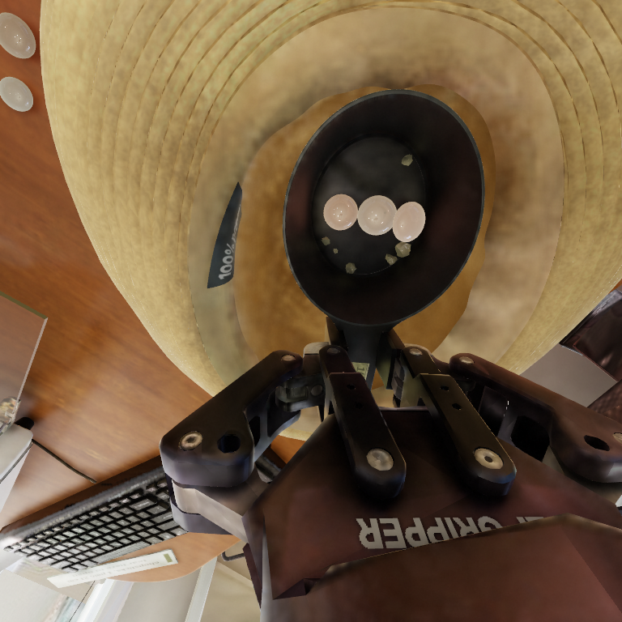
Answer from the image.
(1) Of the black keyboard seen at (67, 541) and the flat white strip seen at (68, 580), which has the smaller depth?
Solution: black keyboard
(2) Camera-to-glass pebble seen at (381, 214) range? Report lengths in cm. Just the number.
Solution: 15.0
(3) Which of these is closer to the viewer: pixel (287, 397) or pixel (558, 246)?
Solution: pixel (287, 397)
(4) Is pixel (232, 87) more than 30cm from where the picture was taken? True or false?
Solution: False
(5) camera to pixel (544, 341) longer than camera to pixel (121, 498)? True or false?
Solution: False
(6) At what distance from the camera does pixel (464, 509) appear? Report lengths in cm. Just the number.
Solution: 6.6
